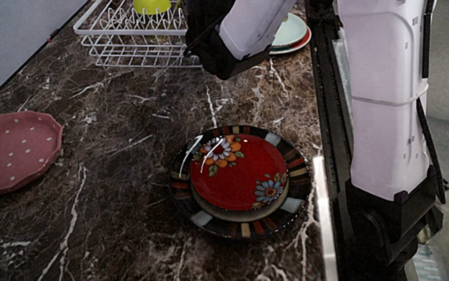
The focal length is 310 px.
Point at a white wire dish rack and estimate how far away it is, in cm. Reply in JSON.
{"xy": [171, 33], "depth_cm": 64.6}
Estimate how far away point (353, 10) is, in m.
0.246
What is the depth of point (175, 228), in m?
0.466
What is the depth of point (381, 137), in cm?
28.9
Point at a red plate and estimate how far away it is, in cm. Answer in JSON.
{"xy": [249, 172], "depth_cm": 51.6}
